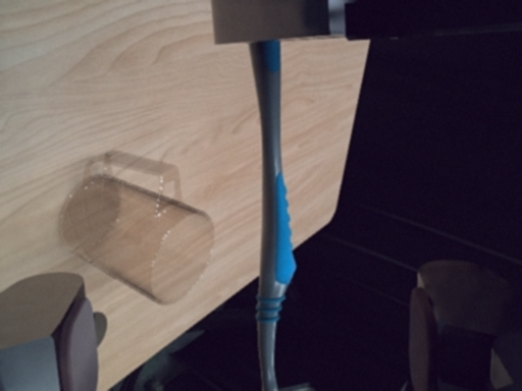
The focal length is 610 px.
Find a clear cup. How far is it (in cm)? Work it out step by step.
Pixel: (153, 227)
Edge pixels: (78, 183), (208, 259)
Apparent size = sqrt((208 - 78)**2 + (259 - 183)**2) = 151 px
Physical size ~ 11.9 cm
Distance from the camera = focal length * physical size / apparent size = 610 * 11.9 / 151 = 48.1 cm
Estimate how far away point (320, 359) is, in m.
2.033
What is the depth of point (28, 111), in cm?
42.0
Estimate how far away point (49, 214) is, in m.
0.470
